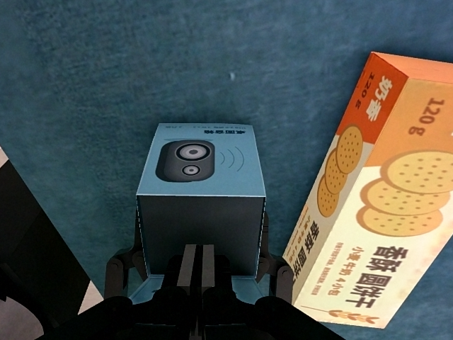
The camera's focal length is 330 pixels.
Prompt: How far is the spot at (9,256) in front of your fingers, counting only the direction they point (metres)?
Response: 0.171 metres

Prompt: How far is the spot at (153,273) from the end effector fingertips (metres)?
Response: 0.072 metres

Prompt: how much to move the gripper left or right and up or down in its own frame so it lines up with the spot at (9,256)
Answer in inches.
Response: 8.1 inches to the left, 3.5 inches down

